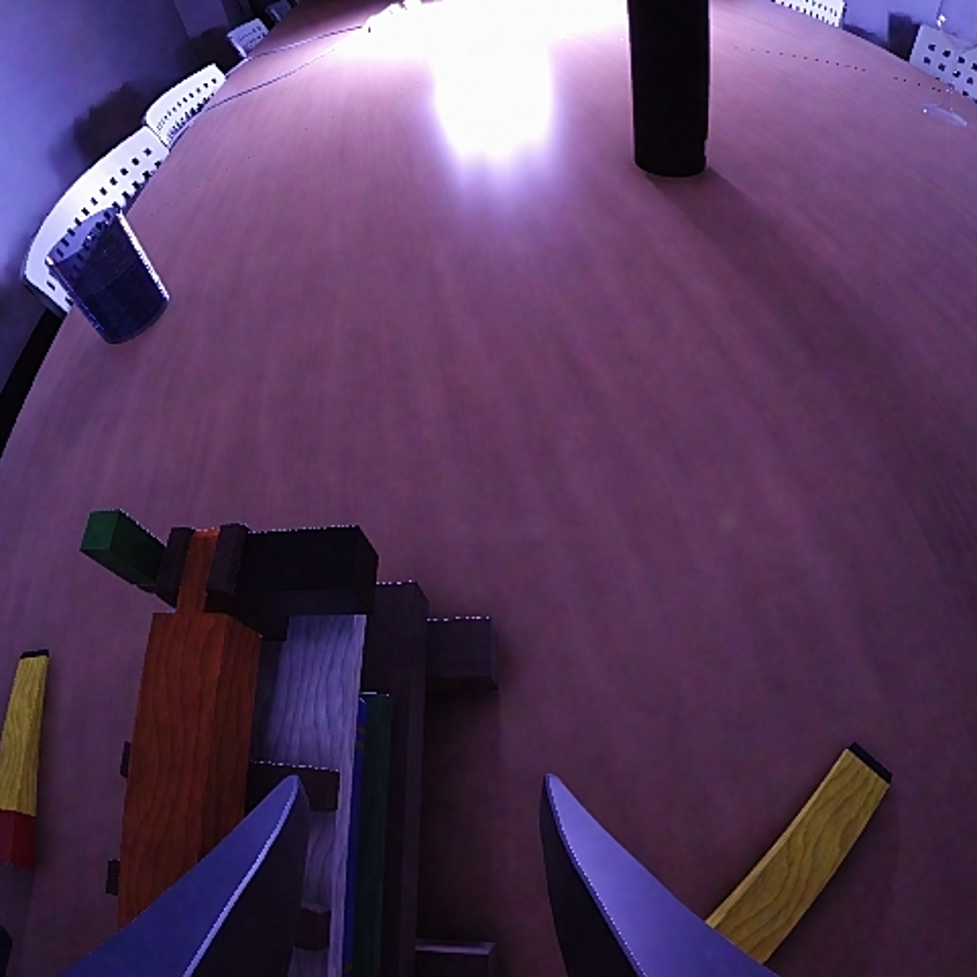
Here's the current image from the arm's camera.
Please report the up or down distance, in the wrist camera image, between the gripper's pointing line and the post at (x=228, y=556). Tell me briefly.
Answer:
That's 1.0 inches up, gripper frame.
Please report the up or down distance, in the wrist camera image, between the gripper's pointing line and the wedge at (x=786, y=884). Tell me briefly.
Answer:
That's 3.6 inches down, gripper frame.
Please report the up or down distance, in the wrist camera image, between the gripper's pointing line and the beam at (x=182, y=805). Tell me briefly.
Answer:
That's 0.8 inches down, gripper frame.
